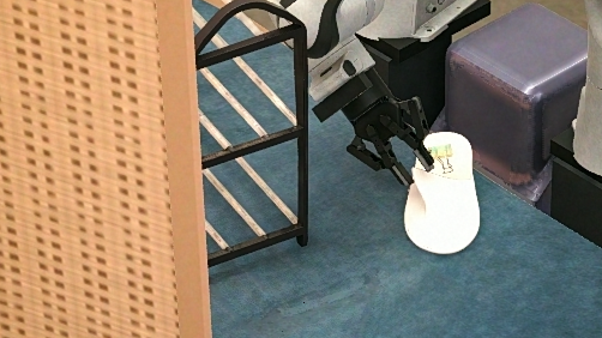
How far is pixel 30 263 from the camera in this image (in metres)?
3.37

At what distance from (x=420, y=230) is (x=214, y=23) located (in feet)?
1.62

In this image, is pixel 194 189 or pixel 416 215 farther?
pixel 416 215

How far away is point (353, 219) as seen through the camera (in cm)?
417.6

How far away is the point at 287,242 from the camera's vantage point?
4.14 metres

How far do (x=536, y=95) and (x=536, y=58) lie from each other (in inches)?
3.37

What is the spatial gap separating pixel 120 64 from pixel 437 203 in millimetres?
1123

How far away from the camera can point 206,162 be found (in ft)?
13.00

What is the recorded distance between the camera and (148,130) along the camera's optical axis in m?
3.15

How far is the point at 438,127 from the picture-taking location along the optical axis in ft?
15.10

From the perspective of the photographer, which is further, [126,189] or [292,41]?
[292,41]

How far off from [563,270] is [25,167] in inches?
41.61

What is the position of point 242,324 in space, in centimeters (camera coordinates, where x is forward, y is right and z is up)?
(398.9, -8.1, -21.7)

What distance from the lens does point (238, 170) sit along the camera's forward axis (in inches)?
168.47

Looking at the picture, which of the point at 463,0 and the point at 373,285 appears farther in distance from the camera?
the point at 463,0

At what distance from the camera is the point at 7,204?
3.33 meters

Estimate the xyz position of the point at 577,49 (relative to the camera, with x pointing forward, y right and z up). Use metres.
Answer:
(4.465, 0.432, 0.186)
